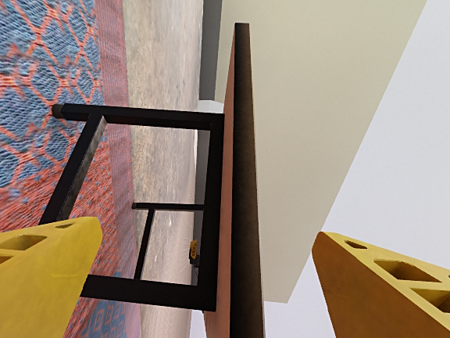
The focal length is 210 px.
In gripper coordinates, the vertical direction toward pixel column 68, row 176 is down.
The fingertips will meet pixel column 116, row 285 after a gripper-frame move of 9.3 centimeters left, 14.3 centimeters down and 5.8 centimeters forward.
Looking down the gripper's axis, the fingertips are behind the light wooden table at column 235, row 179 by 6.9 centimeters.
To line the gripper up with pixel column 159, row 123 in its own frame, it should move 8.5 centimeters left and 3.4 centimeters down.
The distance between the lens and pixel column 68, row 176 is 28.3 centimeters.
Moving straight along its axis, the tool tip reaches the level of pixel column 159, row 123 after 26.2 centimeters.
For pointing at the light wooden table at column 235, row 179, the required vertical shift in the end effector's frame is down.
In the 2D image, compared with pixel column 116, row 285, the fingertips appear higher.
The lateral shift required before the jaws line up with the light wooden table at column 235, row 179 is 2.1 centimeters right.
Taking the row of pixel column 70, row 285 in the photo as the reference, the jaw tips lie above it.
